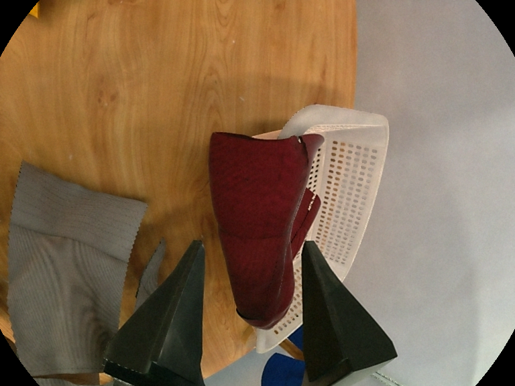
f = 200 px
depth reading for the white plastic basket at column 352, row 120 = 6.1 inches.
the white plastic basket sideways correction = Right: 3.4 inches.
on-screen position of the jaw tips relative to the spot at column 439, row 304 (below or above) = Above.
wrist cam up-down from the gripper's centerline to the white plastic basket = Up: 3.0 inches.
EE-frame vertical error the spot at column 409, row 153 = Up: 0.8 inches.
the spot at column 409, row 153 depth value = 12.2 inches.
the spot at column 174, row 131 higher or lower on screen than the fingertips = Higher.
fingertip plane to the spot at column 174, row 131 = 3.4 inches.
